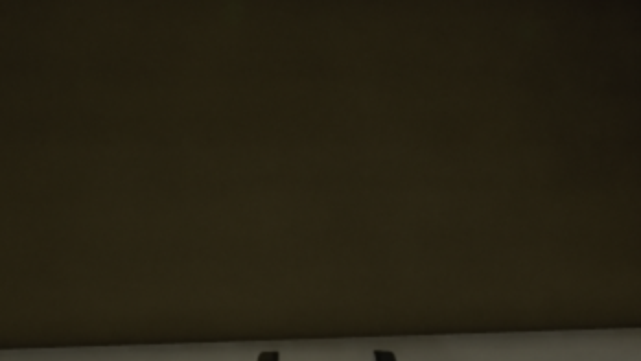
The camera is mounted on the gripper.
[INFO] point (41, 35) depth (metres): 0.285
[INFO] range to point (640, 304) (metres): 0.334
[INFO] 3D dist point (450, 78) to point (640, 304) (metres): 0.156
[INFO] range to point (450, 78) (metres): 0.309
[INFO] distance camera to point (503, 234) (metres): 0.322
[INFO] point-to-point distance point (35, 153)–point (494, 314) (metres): 0.243
